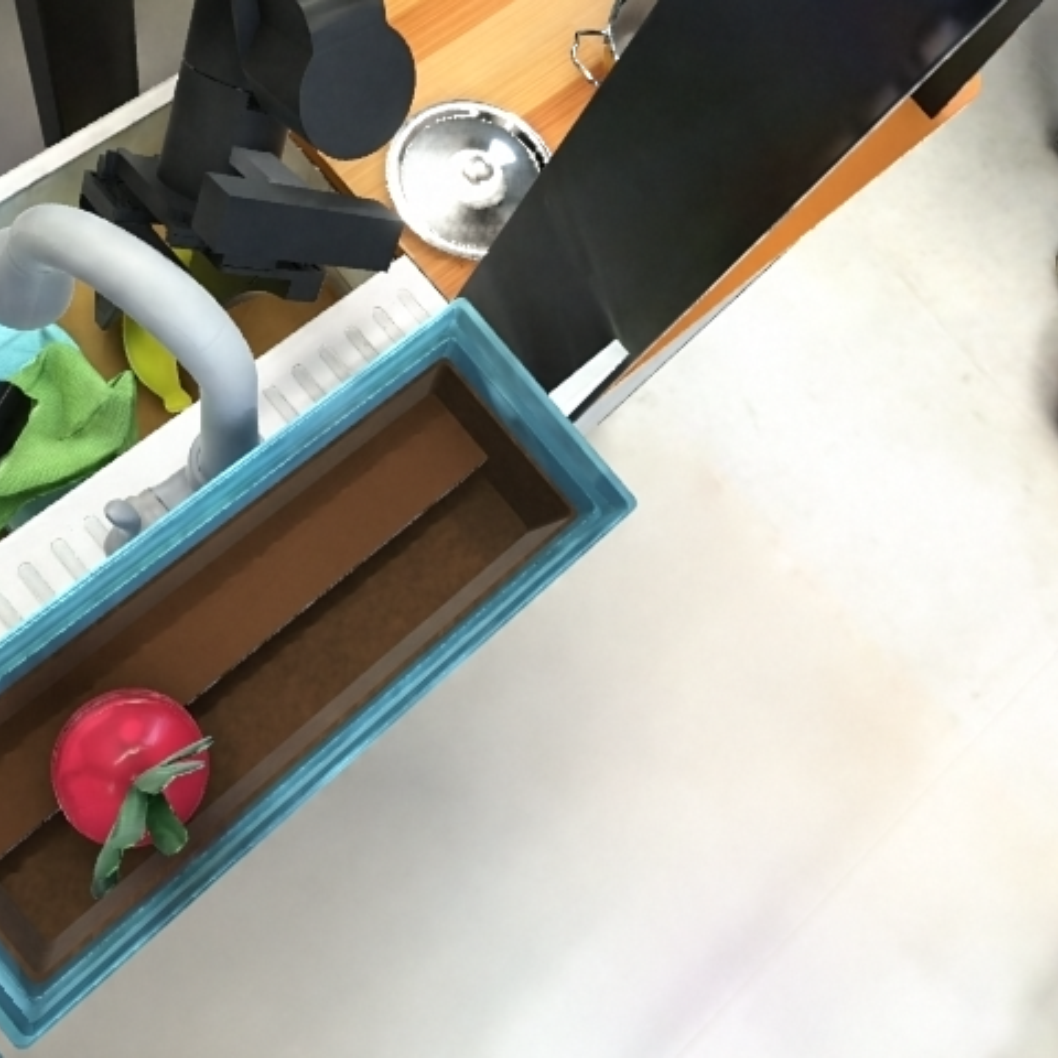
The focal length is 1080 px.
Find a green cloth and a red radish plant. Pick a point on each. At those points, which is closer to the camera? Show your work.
Green cloth: at (45, 419), depth ≈ 53.8 cm
Red radish plant: at (144, 763), depth ≈ 33.1 cm
Depths: 33.1 < 53.8
Closer: red radish plant
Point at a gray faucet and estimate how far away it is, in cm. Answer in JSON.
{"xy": [3, 270], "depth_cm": 36.4}
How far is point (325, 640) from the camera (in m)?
0.414
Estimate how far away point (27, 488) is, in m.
0.522
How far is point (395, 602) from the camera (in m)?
0.423
